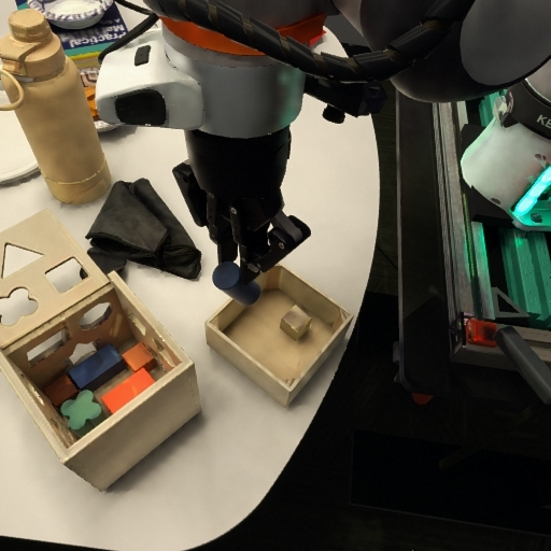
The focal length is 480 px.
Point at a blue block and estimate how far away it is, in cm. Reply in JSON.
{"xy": [110, 361], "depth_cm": 57.1}
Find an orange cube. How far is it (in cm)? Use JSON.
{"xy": [138, 353], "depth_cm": 58.0}
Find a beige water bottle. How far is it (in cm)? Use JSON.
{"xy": [56, 103], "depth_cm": 59.0}
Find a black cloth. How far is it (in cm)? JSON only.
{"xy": [127, 213], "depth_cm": 68.2}
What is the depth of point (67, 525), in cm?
50.5
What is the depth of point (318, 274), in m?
0.700
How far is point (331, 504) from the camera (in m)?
1.216
